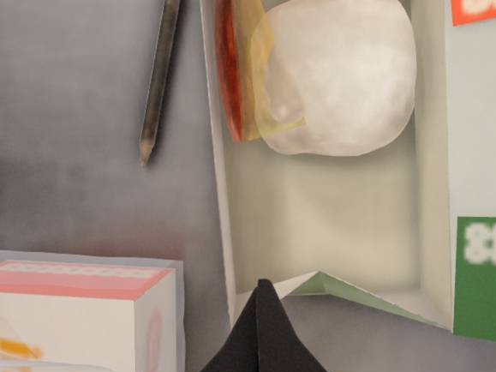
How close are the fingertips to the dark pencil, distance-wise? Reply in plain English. Distance from the claw tips to the dark pencil is estimated at 0.155 meters.
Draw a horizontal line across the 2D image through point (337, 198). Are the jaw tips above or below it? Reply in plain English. The jaw tips appear below point (337, 198) in the 2D image.
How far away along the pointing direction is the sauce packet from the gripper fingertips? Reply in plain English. The forward distance from the fingertips along the gripper's axis to the sauce packet is 0.113 meters.
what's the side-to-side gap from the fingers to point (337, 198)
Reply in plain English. With respect to the gripper tips, the lateral displacement of point (337, 198) is 0.039 meters right.
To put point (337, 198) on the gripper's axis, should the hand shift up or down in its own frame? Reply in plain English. In the end effector's frame, the vertical direction toward point (337, 198) is down.
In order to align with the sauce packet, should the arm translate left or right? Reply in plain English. To center on the sauce packet, the arm must translate left.
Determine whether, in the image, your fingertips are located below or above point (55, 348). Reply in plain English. The fingertips appear above point (55, 348) in the image.
